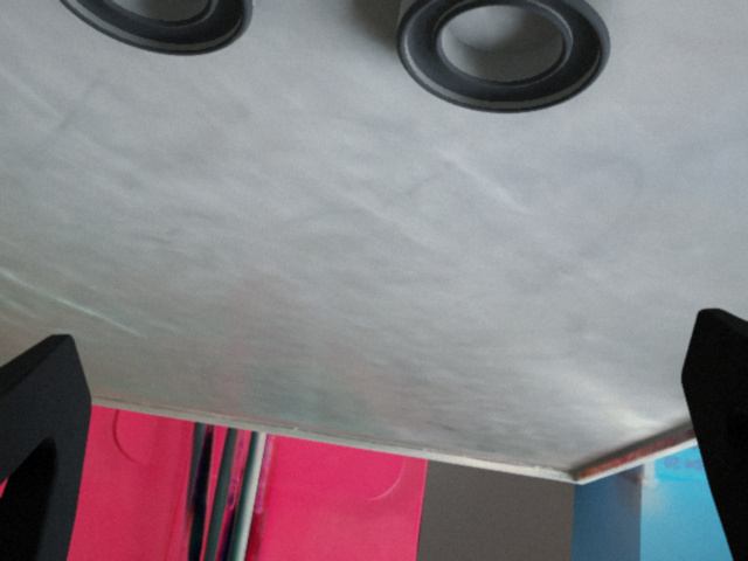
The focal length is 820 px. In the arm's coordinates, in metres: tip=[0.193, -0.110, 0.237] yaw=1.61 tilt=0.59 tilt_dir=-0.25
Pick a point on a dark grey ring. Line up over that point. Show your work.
Dark grey ring: at (575, 40)
Where the gripper would land: above the image
Offset right in the image ≈ 0.046 m
Offset up in the image ≈ -0.117 m
Image right, in the arm's axes = (cos(yaw), sin(yaw)) = (cos(1.61), sin(1.61)) = (-0.039, 0.999)
Image up, in the arm's axes = (-sin(yaw), cos(yaw)) = (-0.999, -0.039)
Move = offset right × image right + offset up × image up = 0.046 × (-0.039, 0.999) + (-0.117) × (-0.999, -0.039) = (0.115, 0.051) m
Target = tip + move = (0.193, -0.110) + (0.115, 0.051) = (0.308, -0.059) m
Length of the move = √(0.115² + 0.051²) = 0.126 m
Lined up before the move (within 0.02 m)? 0.126 ≥ 0.02, so no
